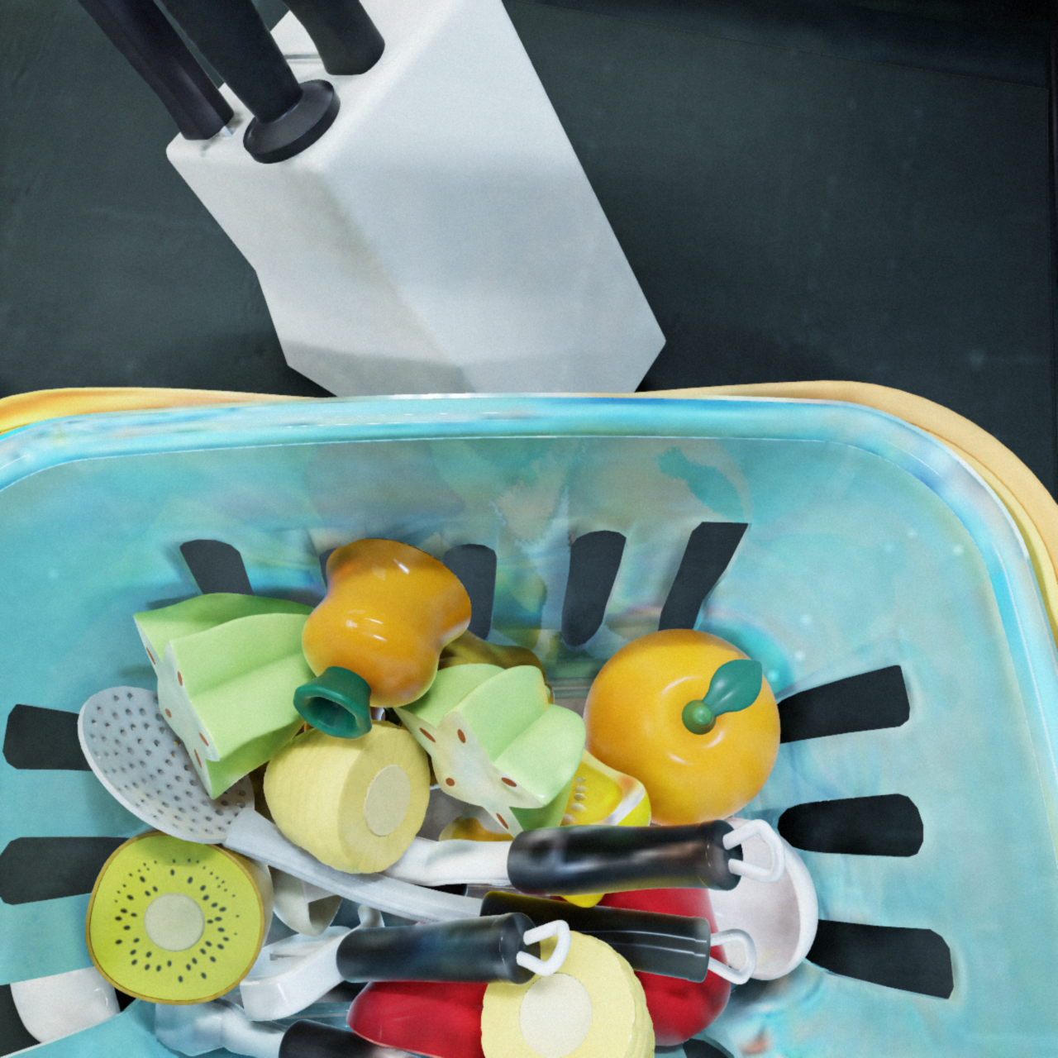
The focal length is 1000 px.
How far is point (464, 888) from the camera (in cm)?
28.7
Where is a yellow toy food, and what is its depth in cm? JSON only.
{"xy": [341, 778], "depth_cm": 23.9}
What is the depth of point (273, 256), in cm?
27.2
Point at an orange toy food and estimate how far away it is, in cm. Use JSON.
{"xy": [370, 621], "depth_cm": 23.2}
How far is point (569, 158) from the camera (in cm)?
27.8
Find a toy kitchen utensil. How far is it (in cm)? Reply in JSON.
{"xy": [701, 864], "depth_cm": 20.8}
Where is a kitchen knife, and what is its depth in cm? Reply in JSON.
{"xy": [350, 28], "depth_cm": 22.2}
